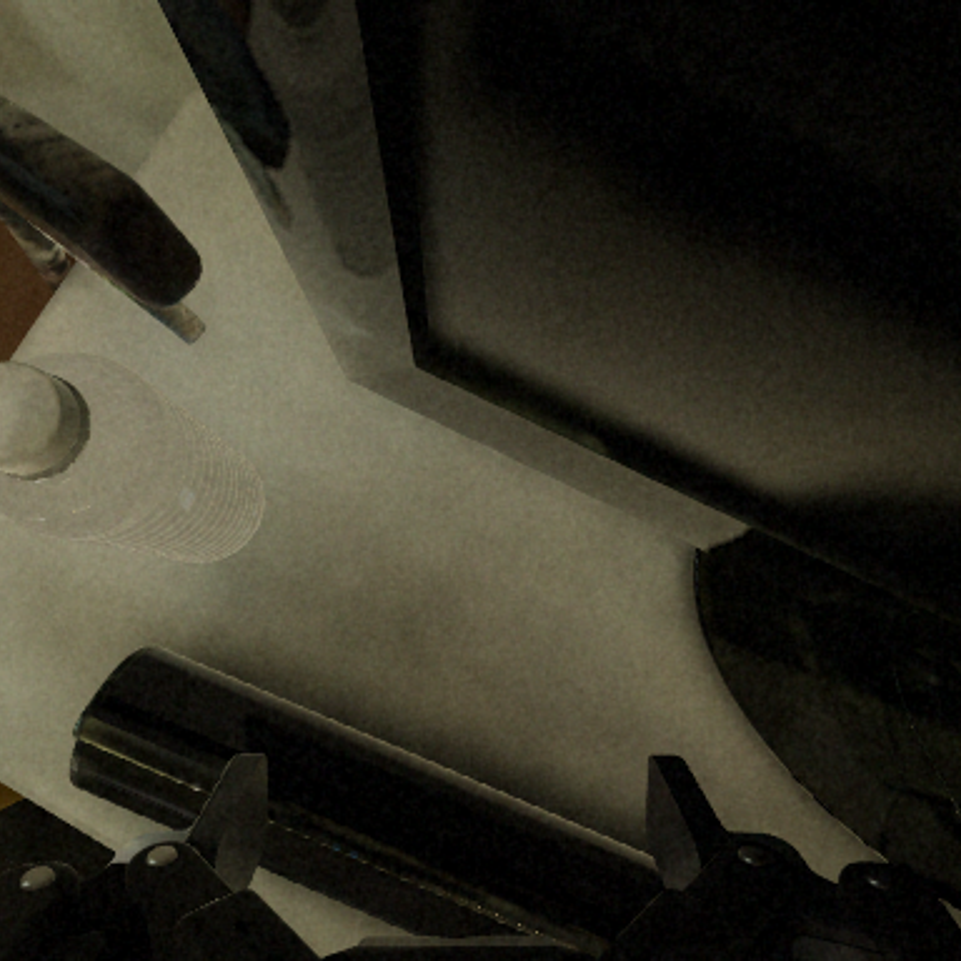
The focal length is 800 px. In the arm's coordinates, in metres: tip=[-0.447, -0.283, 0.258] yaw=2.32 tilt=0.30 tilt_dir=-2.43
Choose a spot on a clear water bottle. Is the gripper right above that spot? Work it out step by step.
Clear water bottle: at (171, 476)
Where the gripper would land: (451, 687)
Offset right in the image: about -0.094 m
Offset up in the image: about 0.081 m
Image right, in the arm's axes = (cos(yaw), sin(yaw)) = (cos(2.32), sin(2.32)) = (-0.681, 0.732)
Image up, in the arm's axes = (-sin(yaw), cos(yaw)) = (-0.732, -0.681)
Move = offset right * image right + offset up * image up = -0.094 * (-0.681, 0.732) + 0.081 * (-0.732, -0.681) = (0.005, -0.124) m
Goal = tip + move = (-0.447, -0.283) + (0.005, -0.124) = (-0.442, -0.407) m
Length of the move = sqrt(0.005^2 + (-0.124)^2) = 0.124 m
Lined up (within 0.02 m)? 0.124 >= 0.02, so no
